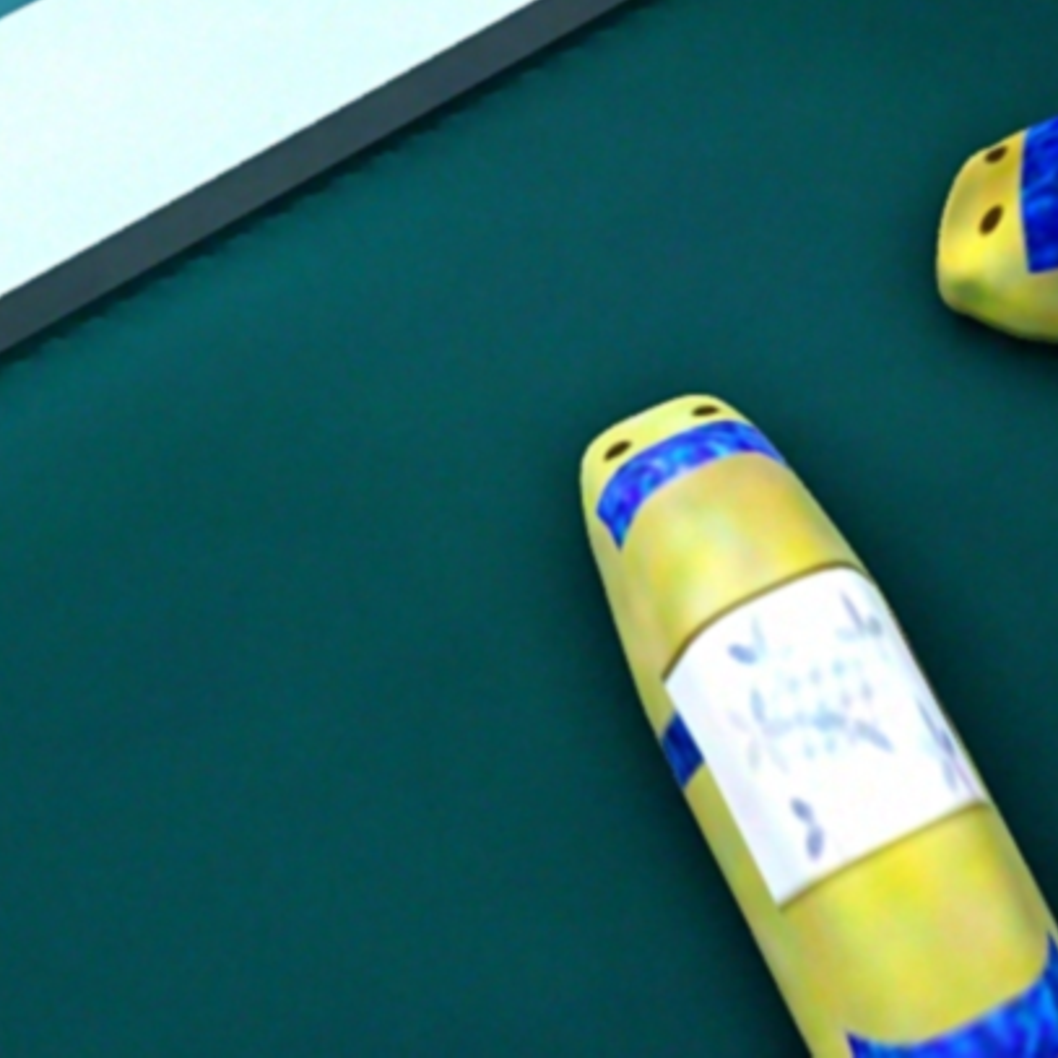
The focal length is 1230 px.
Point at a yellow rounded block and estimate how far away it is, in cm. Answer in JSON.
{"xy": [786, 630], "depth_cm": 11.9}
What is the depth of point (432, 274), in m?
0.185
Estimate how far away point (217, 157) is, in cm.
18.5
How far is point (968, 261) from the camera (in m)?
0.163
